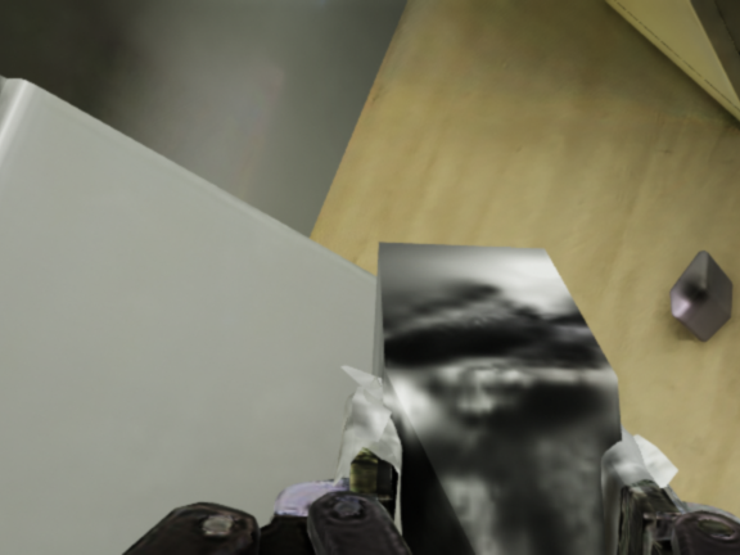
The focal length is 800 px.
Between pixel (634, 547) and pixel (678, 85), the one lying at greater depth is pixel (678, 85).
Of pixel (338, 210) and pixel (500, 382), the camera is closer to pixel (500, 382).
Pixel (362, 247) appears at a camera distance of 103.5 centimetres.
